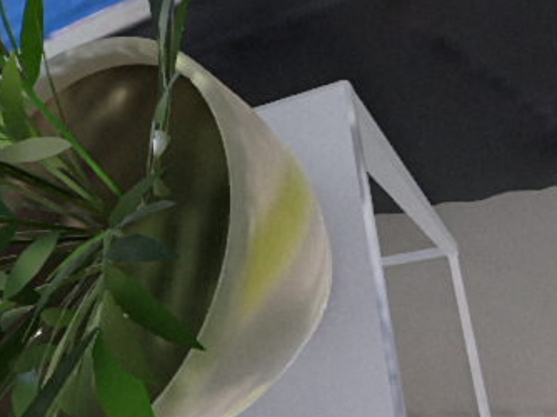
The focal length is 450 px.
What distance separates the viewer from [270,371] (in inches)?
7.74

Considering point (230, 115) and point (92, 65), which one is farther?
point (92, 65)

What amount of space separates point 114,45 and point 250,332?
0.453ft

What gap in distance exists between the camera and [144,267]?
0.598ft

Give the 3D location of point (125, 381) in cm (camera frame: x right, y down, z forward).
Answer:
(-2.0, 2.2, 6.0)

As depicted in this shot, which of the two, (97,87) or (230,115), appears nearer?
(230,115)

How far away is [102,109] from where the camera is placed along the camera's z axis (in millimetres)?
216

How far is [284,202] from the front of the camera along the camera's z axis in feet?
0.587

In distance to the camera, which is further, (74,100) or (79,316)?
(74,100)

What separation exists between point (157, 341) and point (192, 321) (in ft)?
0.054

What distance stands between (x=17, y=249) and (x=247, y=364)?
0.415 ft

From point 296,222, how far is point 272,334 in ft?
0.146

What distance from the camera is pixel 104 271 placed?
94mm

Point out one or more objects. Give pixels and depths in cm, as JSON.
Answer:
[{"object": "green plant", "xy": [104, 287], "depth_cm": 8.9}]

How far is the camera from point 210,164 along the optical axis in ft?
0.590

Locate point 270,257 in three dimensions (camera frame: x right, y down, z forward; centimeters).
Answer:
(-0.3, 1.7, 16.5)

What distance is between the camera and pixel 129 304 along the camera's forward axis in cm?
8.2

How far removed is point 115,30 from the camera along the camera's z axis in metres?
0.489
